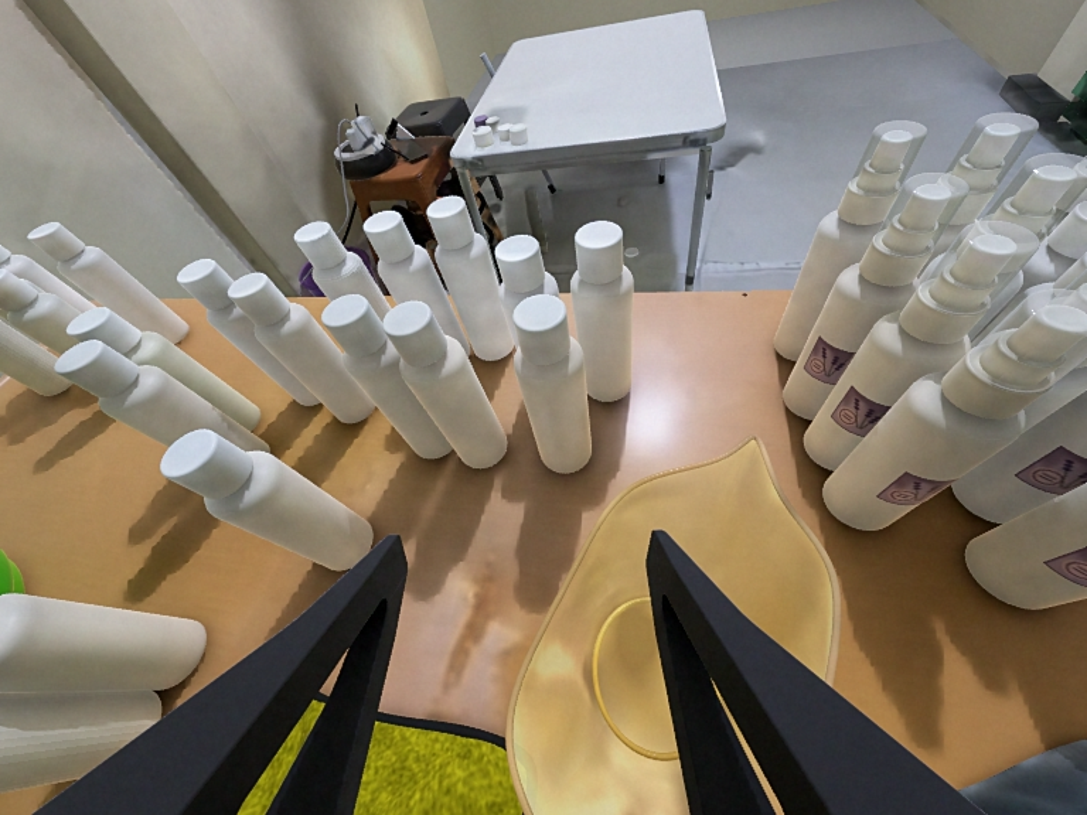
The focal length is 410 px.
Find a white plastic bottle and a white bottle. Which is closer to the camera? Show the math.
White plastic bottle: at (292, 518), depth ≈ 21.6 cm
White bottle: at (145, 409), depth ≈ 25.4 cm
Compare the depths: 21.6 < 25.4
Closer to the camera: white plastic bottle
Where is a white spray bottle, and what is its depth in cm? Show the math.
Position in the image: (917, 461)
Endpoints: (904, 393), (961, 476)
Apparent span = √((961 - 904)² + (476 - 393)²) = 101 px
Physical span ≈ 4.4 cm
Distance from the camera = focal length · physical span / apparent span = 410 · 4.4 / 101 = 17.9 cm
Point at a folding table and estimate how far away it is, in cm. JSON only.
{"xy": [575, 120], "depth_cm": 110.1}
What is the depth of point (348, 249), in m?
1.579
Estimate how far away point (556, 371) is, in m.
0.205
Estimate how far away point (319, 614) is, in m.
0.077
